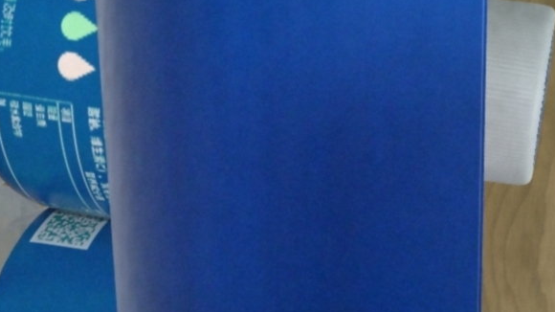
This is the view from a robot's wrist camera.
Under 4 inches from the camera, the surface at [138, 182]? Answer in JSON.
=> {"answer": true}
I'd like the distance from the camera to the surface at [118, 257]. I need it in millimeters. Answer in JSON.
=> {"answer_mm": 64}
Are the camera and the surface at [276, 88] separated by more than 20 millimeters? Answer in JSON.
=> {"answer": true}
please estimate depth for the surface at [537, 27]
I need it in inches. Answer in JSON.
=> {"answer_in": 6.9}
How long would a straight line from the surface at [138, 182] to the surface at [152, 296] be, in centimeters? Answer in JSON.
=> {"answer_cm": 0.7}
